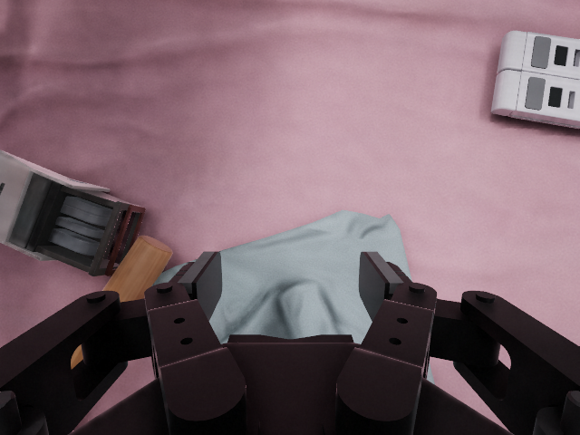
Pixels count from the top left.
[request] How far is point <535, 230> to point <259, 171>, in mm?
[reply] Somewhere around 211 millimeters.
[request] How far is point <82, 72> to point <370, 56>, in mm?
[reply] Somewhere around 235 millimeters.
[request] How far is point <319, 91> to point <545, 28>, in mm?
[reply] Somewhere around 182 millimeters.
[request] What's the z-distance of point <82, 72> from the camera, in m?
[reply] The camera is 0.257 meters from point <82, 72>.
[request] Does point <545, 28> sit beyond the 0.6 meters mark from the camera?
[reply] No
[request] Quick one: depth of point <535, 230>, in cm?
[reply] It's 23.1 centimeters away.
